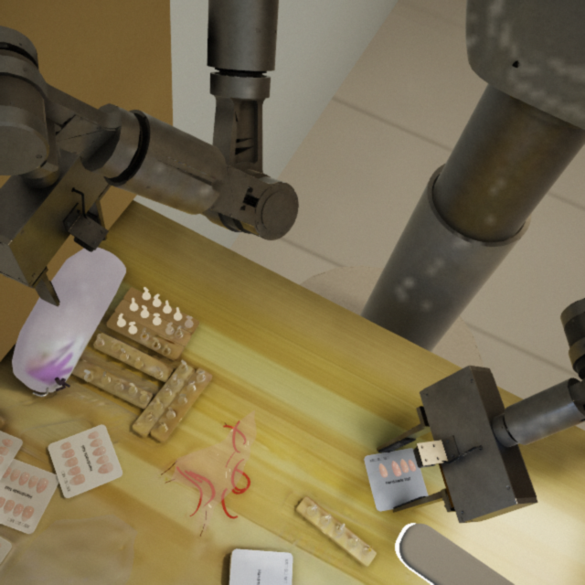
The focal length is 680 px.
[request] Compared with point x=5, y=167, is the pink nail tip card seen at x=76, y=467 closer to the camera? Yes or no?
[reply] no
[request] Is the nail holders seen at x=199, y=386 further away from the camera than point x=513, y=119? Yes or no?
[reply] yes
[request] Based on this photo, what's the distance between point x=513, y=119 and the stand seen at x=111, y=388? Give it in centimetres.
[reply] 60.7cm
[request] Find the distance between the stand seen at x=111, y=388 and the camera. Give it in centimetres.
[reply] 91.2cm
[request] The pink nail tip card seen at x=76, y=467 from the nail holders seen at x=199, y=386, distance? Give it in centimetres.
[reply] 18.7cm
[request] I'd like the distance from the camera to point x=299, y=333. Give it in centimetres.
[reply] 100.4cm
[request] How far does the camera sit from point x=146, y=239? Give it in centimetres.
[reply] 104.3cm
